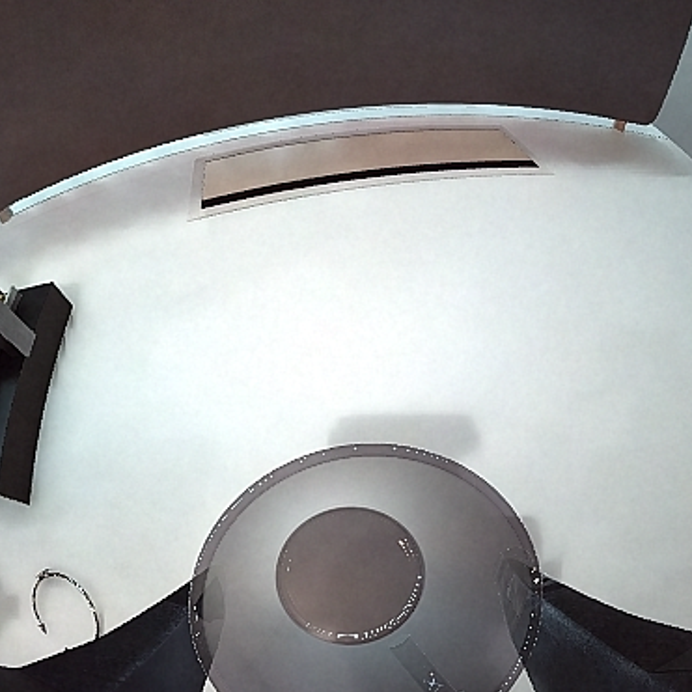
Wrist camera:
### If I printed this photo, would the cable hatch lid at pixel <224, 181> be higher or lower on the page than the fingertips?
In the photo, the cable hatch lid at pixel <224, 181> appears higher than the fingertips.

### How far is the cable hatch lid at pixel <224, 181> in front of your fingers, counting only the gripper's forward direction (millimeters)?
The cable hatch lid at pixel <224, 181>: 275 millimeters.

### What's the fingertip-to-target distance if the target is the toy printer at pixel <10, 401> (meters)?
Something like 0.24 meters.

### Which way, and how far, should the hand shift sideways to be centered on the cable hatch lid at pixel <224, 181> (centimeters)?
About 12 centimeters left.

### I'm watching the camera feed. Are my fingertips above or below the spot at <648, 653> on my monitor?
In the photo, the fingertips are above the spot at <648, 653>.

